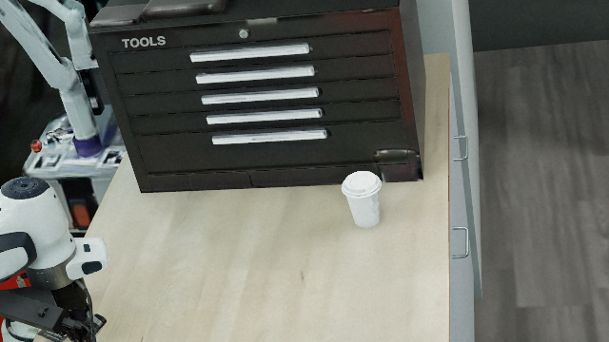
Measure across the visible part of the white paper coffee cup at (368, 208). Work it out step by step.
Actual span ≈ 5.7 cm
Edges: (352, 212), (379, 207)
Apparent span = sqrt((379 - 352)^2 + (212 - 207)^2) = 27 px
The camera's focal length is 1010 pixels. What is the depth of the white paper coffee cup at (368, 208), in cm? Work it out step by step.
Depth = focal length * actual span / apparent span = 1010 * 5.7 / 27 = 213.2 cm
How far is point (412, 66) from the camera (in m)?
2.158
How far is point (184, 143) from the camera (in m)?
2.242
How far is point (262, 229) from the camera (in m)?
2.147
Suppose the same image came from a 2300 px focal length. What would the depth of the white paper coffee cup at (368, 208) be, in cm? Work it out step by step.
Depth = focal length * actual span / apparent span = 2300 * 5.7 / 27 = 485.6 cm
